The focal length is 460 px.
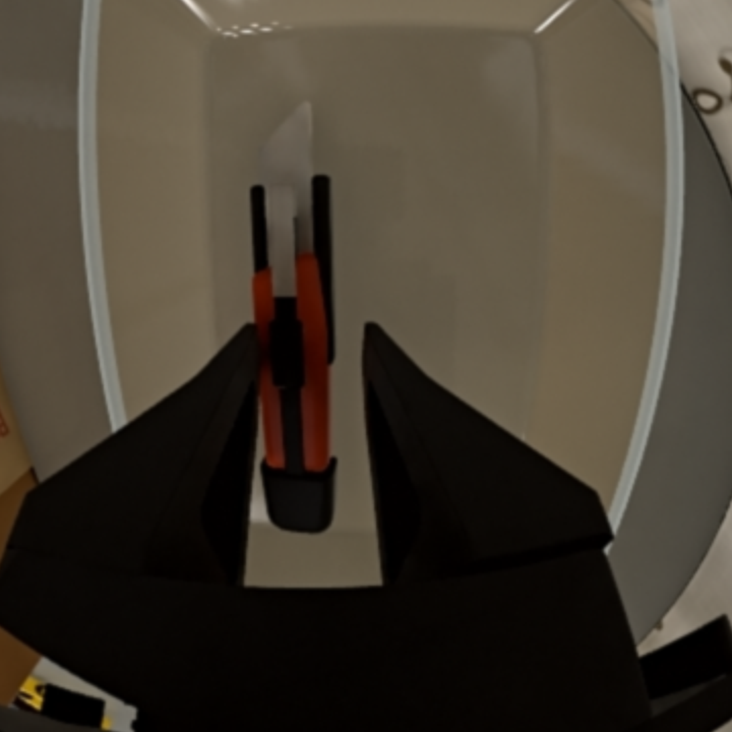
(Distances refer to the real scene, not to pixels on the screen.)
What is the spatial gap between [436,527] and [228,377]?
0.045m

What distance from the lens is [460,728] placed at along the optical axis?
0.034 metres

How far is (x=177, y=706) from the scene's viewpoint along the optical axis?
35mm

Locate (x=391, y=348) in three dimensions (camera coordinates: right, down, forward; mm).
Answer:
(5, -4, 97)

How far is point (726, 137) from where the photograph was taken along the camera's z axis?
110 millimetres

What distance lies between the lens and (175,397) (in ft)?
0.238

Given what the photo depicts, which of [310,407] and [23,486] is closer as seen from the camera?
[310,407]

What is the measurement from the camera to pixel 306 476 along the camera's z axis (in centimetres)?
13.3

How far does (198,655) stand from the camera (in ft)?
0.124

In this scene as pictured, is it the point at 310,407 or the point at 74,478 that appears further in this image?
the point at 310,407

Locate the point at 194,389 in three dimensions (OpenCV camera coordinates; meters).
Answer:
(-0.029, 0.005, 0.076)

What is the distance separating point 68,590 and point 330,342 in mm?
89

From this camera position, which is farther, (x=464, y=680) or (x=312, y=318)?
(x=312, y=318)

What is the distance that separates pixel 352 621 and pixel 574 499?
29 mm

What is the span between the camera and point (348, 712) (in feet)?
0.117

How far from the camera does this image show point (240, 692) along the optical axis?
37mm

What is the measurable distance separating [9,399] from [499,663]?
18.3cm
